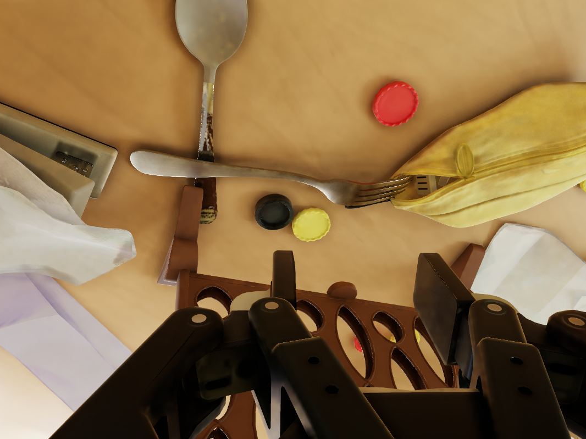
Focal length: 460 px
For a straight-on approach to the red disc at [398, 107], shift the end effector 58 mm right and 39 mm up.
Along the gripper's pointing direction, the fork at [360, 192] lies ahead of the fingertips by 169 mm.
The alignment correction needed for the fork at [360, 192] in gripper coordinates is 32 mm right and 19 mm down.
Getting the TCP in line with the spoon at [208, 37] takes 69 mm left and 85 mm up.
